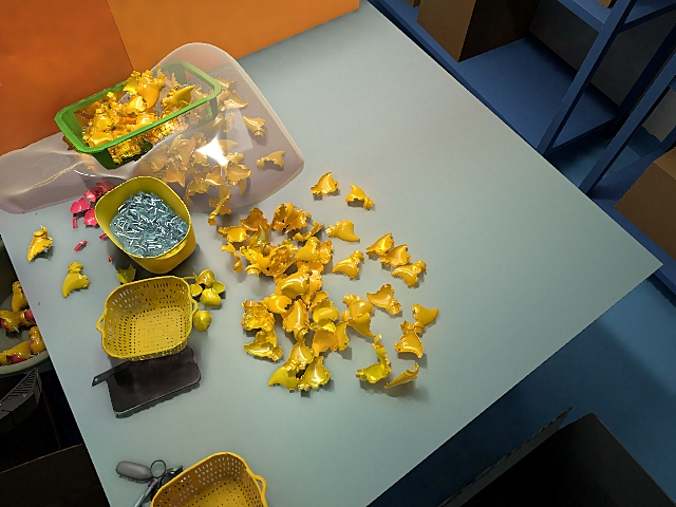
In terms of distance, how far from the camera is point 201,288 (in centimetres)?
105.6

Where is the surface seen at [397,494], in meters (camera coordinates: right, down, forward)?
(0.185, 0.748, 1.549)

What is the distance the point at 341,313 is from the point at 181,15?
847 mm

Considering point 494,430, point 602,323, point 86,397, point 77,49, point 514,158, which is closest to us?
point 86,397

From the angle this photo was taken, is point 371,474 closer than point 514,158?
Yes

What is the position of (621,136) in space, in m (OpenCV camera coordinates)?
(0.965, -0.397, 1.701)

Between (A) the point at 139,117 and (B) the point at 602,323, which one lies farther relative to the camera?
(B) the point at 602,323

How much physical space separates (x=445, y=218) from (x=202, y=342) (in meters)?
0.62

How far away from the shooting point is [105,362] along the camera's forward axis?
98.5 centimetres

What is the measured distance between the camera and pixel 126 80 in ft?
4.06

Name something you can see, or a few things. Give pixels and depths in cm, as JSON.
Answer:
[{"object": "yellow tub", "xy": [108, 201], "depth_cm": 108.3}, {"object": "dark flat box", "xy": [151, 374], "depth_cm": 96.5}, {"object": "yellow half shell", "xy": [43, 245], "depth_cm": 108.4}, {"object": "yellow mesh basket", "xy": [147, 335], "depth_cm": 100.9}]

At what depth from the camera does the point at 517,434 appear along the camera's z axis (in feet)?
5.42

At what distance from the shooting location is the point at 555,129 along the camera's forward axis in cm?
194.3

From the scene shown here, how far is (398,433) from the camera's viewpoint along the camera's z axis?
935 millimetres

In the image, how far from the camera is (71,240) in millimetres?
1124

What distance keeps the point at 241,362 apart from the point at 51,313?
414 millimetres

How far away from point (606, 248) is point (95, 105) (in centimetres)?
127.9

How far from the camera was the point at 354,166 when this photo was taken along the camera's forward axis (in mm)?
1260
